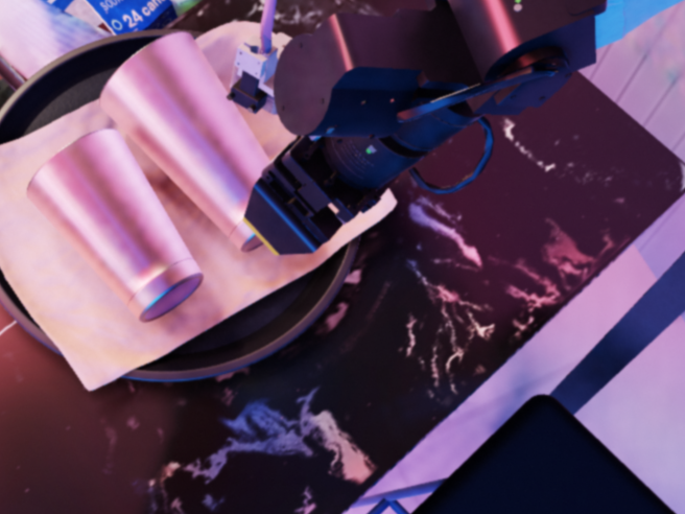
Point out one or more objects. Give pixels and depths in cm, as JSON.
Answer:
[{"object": "smaller silver shaker tin", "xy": [113, 188], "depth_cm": 87.8}, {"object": "wider silver shaker tin", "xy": [212, 156], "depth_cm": 90.7}]

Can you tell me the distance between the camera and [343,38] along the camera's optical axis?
2.085ft

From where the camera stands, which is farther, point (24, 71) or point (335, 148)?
point (24, 71)

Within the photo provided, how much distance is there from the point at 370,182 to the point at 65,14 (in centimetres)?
47.5

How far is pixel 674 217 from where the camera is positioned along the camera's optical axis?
2.072 metres

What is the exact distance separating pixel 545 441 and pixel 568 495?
0.198 feet

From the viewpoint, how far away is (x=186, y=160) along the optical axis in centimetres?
91.1

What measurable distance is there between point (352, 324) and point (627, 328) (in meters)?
0.561

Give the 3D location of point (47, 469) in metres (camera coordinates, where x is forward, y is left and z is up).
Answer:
(0.870, 0.220, -0.159)

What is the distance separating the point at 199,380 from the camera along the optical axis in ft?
2.999

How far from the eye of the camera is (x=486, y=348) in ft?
3.137

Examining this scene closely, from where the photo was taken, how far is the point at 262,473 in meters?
0.891

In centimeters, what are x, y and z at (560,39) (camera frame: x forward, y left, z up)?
(64.1, -11.5, 11.6)

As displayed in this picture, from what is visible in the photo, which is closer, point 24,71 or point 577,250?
point 577,250

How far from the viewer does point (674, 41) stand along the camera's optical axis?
188.3cm

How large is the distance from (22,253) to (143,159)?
12.9 centimetres

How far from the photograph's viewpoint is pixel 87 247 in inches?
34.72
